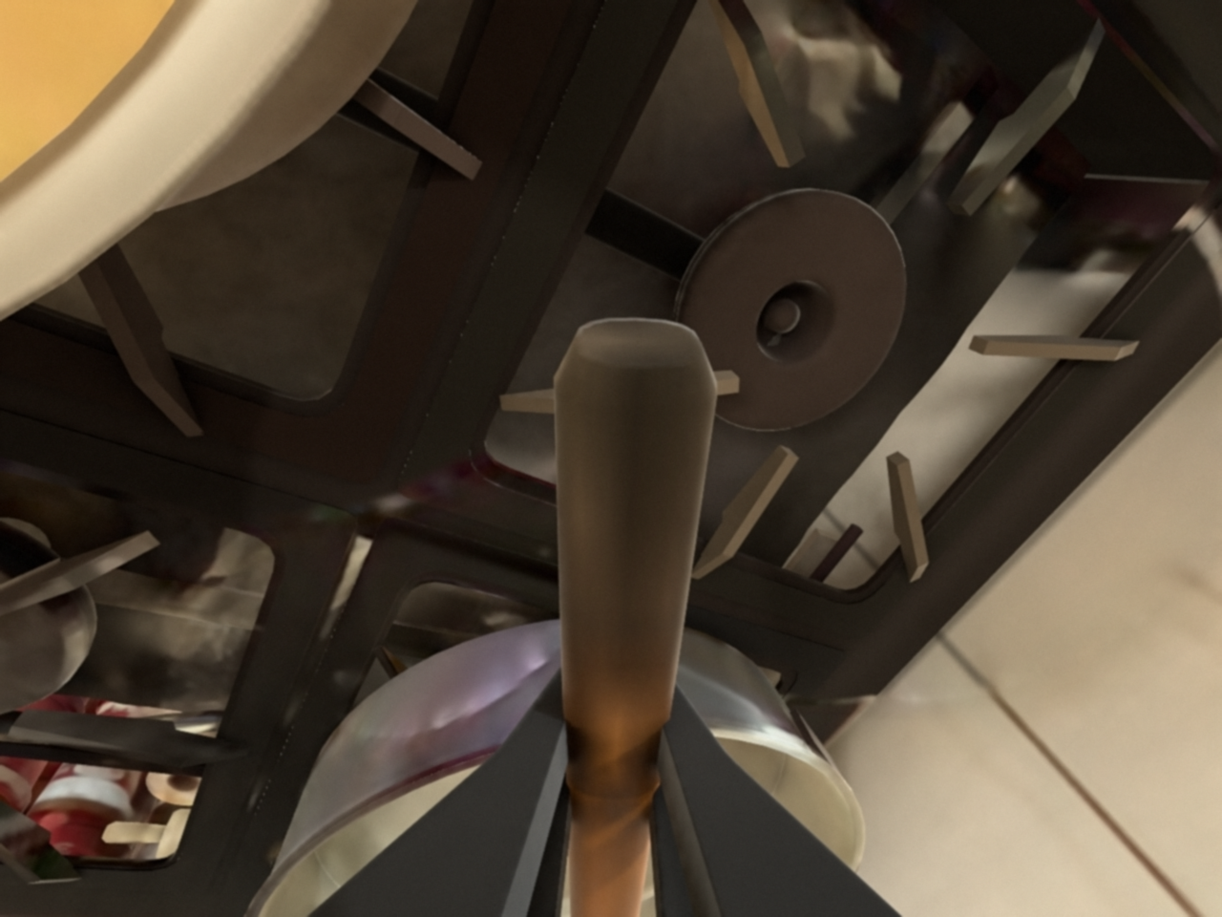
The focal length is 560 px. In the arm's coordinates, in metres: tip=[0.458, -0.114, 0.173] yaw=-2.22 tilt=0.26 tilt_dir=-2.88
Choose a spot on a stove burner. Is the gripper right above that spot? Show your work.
Stove burner: pixel (748, 278)
Going straight down, the gripper lands at: (547, 404)
Error right in the image: about 0.098 m
Error up in the image: about 0.040 m
Image right, in the arm's axes = (cos(yaw), sin(yaw)) = (cos(-2.22), sin(-2.22)) = (-0.605, -0.797)
Image up, in the arm's axes = (-sin(yaw), cos(yaw)) = (0.797, -0.605)
Move = error right * image right + error up * image up = 0.098 * (-0.605, -0.797) + 0.040 * (0.797, -0.605) = (-0.027, -0.102) m
Goal = tip + move = (0.458, -0.114) + (-0.027, -0.102) = (0.431, -0.216) m
Length of the move = sqrt((-0.027)^2 + (-0.102)^2) = 0.106 m
Lined up (within 0.02 m)? 0.106 >= 0.02, so no
